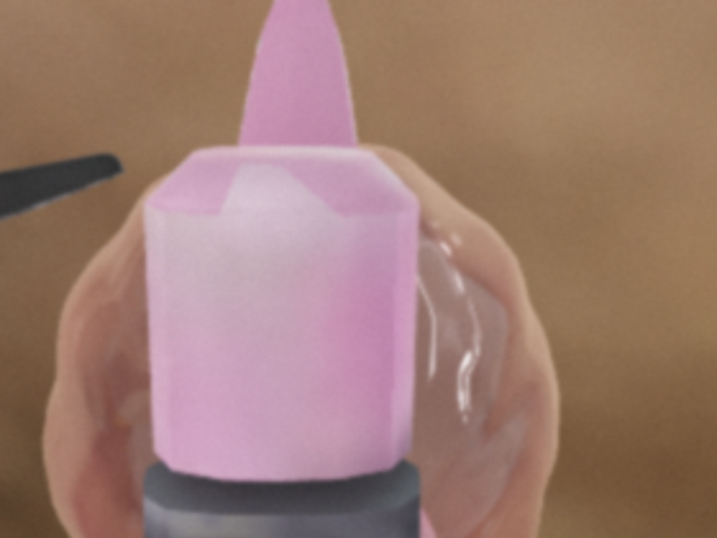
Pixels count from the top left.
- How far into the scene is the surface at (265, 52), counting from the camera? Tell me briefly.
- 10.8 cm, roughly.
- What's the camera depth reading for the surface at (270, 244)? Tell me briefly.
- Maybe 5.1 cm.
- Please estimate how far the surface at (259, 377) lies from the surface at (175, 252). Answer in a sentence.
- I get 0.7 cm.
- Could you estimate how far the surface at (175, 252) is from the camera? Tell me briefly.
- 5.2 cm.
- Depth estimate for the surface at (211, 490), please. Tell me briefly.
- About 5.7 cm from the camera.
